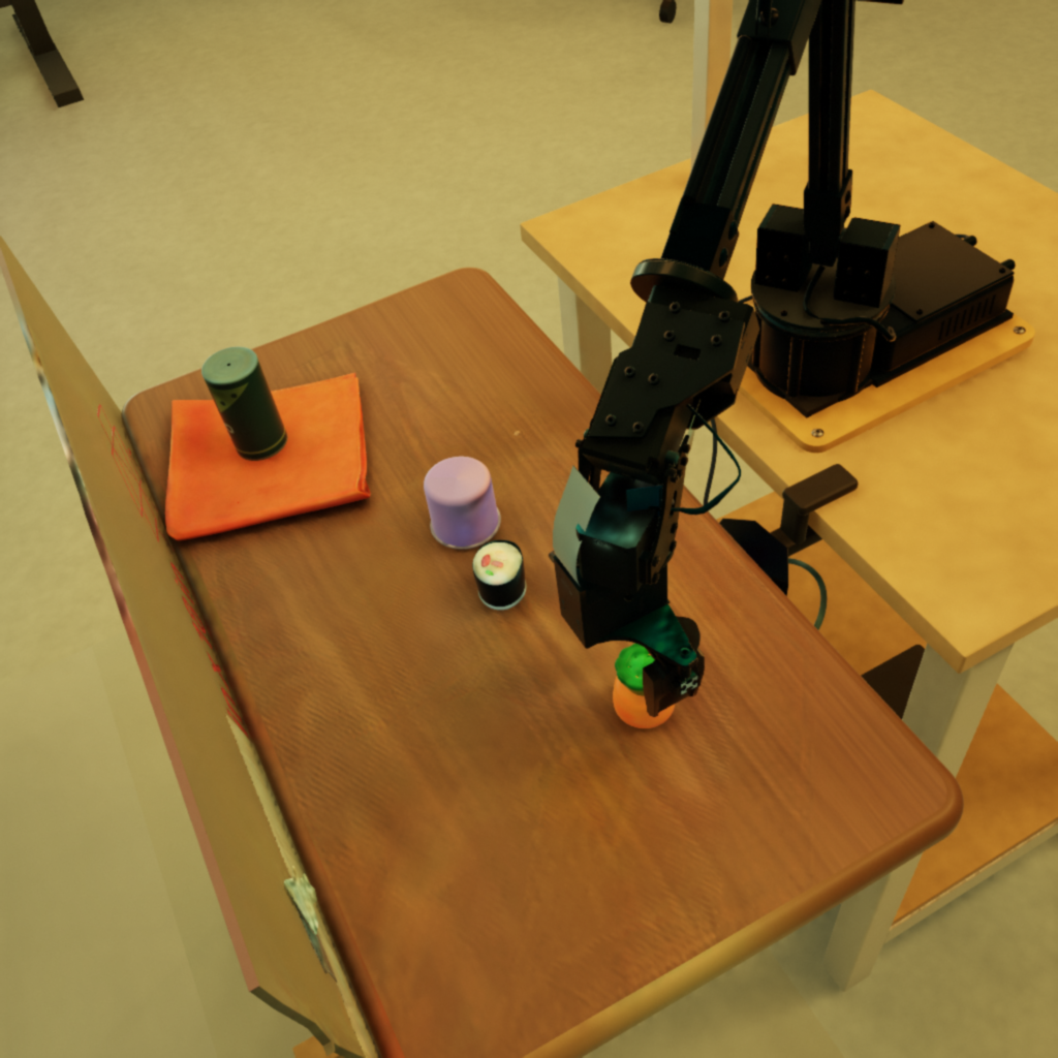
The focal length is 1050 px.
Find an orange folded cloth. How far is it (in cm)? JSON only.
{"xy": [337, 477], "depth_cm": 76.3}
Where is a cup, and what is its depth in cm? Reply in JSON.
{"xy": [454, 523], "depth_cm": 70.0}
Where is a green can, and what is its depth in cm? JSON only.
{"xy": [251, 396], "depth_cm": 74.2}
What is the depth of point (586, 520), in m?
0.473
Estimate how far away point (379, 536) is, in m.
0.734
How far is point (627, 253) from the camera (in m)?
0.944
